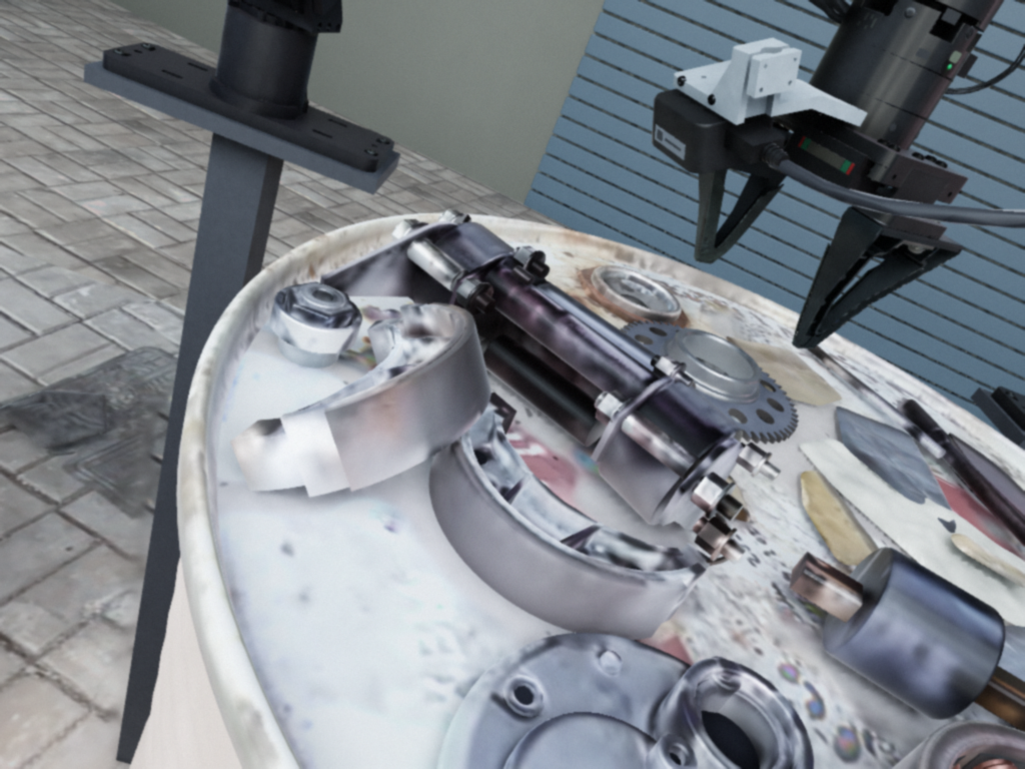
width across the hex nut - 35 mm.
the grey sandpaper at pixel (903, 459)–the grey brake shoe at pixel (349, 433) distance - 365 mm.
deeper of the grey brake shoe at pixel (349, 433) and the hex nut - The hex nut.
farther from lens, the grey sandpaper or the black starter motor at pixel (642, 436) - The grey sandpaper.
